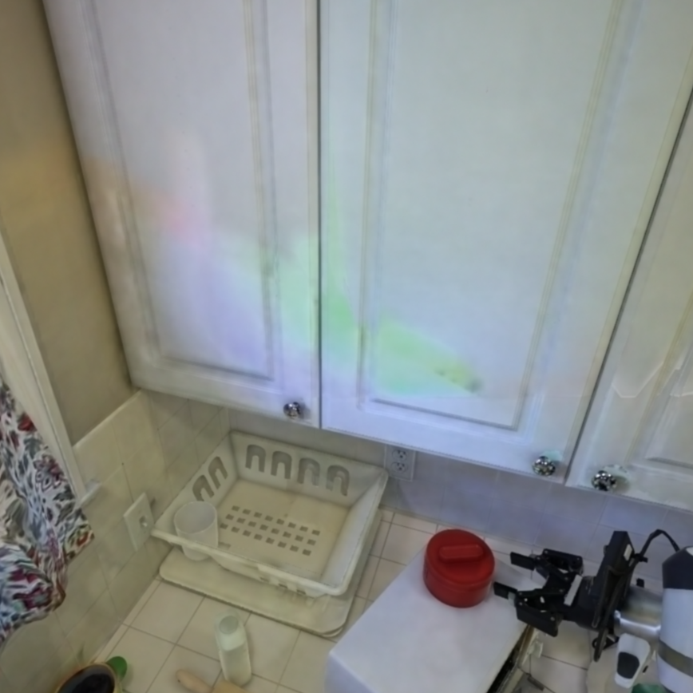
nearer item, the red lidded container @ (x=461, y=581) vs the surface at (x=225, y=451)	red lidded container @ (x=461, y=581)
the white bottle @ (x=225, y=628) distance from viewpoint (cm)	89.2
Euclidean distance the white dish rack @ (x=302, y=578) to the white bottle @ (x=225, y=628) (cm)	17.1
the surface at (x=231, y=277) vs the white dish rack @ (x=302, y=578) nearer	surface at (x=231, y=277)
